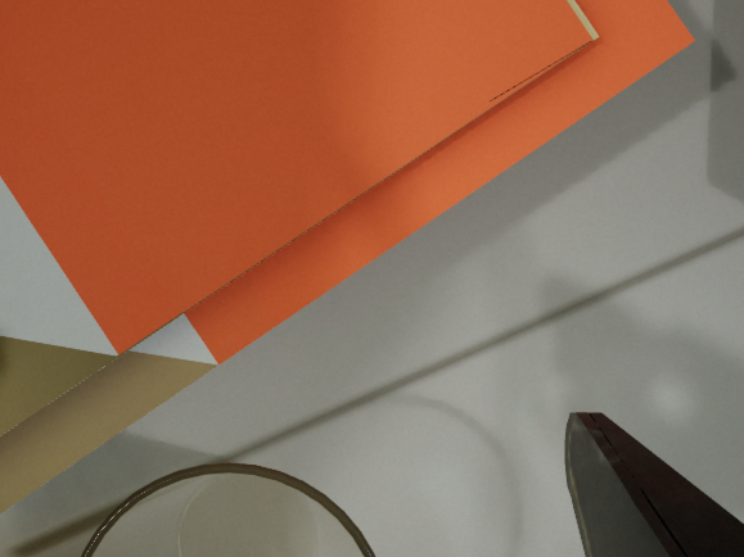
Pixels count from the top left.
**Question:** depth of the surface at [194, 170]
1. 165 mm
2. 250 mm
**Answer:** 2. 250 mm

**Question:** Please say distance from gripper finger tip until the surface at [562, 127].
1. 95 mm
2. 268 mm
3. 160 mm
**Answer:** 3. 160 mm

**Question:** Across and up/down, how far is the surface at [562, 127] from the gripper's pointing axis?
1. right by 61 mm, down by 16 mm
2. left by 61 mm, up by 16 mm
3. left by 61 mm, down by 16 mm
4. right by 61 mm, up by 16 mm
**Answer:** 1. right by 61 mm, down by 16 mm

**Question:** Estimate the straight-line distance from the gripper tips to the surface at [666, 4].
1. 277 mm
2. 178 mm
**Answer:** 2. 178 mm

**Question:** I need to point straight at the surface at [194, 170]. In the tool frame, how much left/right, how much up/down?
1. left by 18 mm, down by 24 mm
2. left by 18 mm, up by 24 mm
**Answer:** 1. left by 18 mm, down by 24 mm

